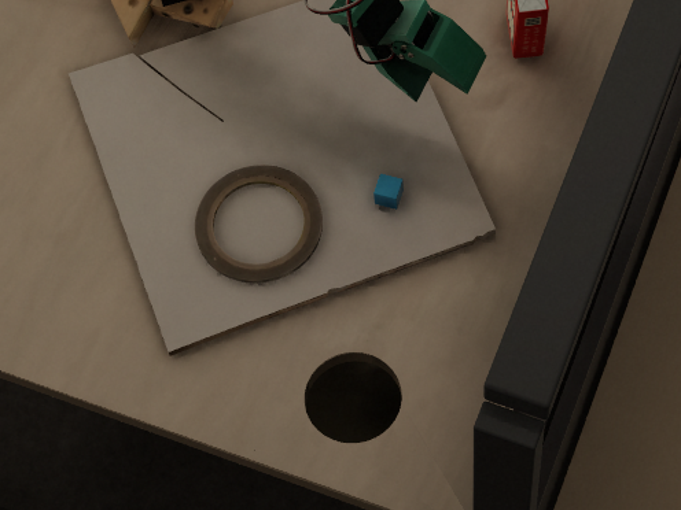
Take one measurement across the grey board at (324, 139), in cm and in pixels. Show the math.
True size ≈ 29.0 cm
Edges: (119, 214), (436, 99)
Size in pixels = sqrt((436 - 119)^2 + (214 - 99)^2) = 337 px
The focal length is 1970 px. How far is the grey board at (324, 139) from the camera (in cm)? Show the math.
Depth = focal length * true size / size in pixels = 1970 * 29.0 / 337 = 169.5 cm
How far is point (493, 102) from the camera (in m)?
1.725
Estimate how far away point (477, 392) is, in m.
1.603
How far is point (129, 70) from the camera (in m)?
1.733
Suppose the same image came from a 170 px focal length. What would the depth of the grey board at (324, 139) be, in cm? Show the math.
Depth = focal length * true size / size in pixels = 170 * 29.0 / 337 = 14.6 cm
